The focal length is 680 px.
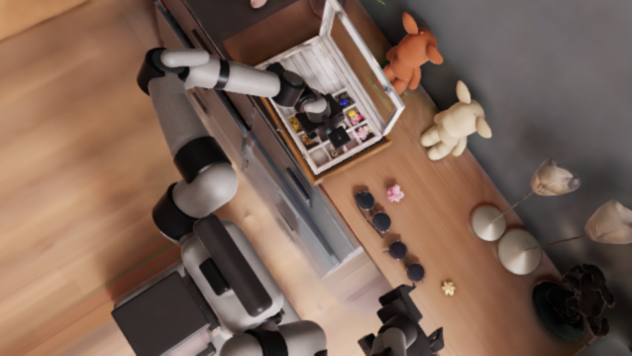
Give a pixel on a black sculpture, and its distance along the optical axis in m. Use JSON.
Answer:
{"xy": [547, 297], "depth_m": 1.743}

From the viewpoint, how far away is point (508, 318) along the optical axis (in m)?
1.733

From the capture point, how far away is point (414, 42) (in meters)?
1.645

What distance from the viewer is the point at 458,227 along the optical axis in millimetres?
1781

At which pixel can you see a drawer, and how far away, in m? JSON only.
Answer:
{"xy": [323, 250], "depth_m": 2.010}

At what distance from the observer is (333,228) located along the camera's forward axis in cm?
182.6

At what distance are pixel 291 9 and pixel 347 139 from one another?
0.522 m

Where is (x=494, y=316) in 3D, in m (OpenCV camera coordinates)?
(0.458, 0.355, 1.729)

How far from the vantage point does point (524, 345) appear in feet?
5.642

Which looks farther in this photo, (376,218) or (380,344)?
(376,218)

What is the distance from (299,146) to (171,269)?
71.3 centimetres

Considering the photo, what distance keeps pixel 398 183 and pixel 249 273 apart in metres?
0.806

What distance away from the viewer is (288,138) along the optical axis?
173.9cm

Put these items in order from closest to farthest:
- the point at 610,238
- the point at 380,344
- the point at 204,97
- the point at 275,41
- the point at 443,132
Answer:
the point at 380,344 < the point at 610,238 < the point at 443,132 < the point at 275,41 < the point at 204,97

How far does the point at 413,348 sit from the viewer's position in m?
1.230

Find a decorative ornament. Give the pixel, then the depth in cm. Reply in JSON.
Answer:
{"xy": [617, 222], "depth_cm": 132.7}

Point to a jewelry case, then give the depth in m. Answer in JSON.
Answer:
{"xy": [348, 56], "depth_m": 1.722}

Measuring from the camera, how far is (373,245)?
5.700ft

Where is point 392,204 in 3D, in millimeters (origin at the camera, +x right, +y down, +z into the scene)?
(202, 70, 1774)

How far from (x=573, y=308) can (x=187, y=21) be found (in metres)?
1.305

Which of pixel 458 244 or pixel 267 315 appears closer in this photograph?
pixel 267 315

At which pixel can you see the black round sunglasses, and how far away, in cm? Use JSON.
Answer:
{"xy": [417, 270], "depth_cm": 171.2}
